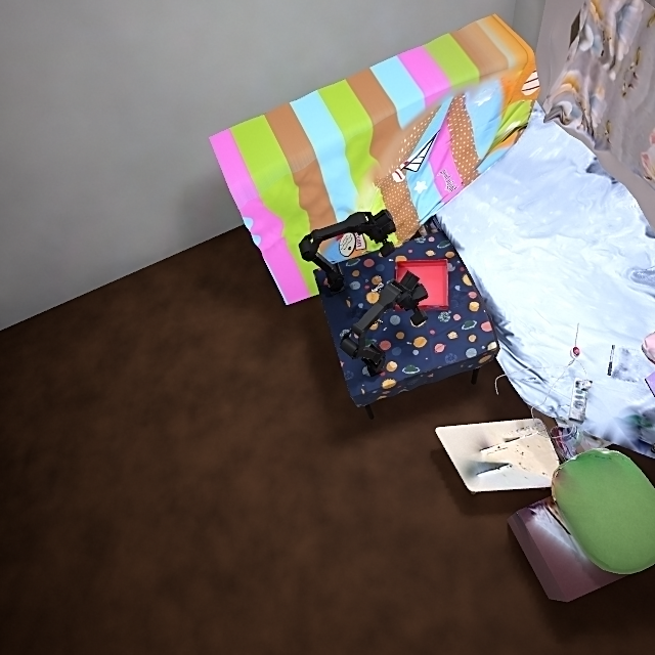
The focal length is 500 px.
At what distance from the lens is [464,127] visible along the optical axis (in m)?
2.352

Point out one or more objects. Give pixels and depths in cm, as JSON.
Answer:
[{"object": "cream furniture", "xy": [505, 459], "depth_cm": 219.4}, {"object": "colorful striped panel", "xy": [301, 182], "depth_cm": 221.3}]

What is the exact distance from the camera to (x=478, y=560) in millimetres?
2266

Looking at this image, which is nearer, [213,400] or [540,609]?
[540,609]

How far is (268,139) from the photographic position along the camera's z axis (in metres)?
2.194

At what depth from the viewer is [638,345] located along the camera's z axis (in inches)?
79.17

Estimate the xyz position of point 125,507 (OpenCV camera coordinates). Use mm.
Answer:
(-1078, 958, 2682)

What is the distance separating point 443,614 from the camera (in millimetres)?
2199

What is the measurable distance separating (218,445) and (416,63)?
6.972 feet

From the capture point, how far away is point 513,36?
86.43 inches

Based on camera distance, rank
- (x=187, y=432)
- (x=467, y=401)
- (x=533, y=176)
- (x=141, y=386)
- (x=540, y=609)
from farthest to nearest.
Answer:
(x=141, y=386) → (x=187, y=432) → (x=467, y=401) → (x=533, y=176) → (x=540, y=609)

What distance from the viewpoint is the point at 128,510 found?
2.672 metres

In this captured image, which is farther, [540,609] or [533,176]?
[533,176]

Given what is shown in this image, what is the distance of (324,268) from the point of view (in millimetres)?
2223

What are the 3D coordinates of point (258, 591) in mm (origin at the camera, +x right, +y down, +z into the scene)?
(-327, 1247, 2379)

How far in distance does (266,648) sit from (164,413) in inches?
51.65

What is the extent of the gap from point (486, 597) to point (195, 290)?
7.665 feet

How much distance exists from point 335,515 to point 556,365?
1248 mm
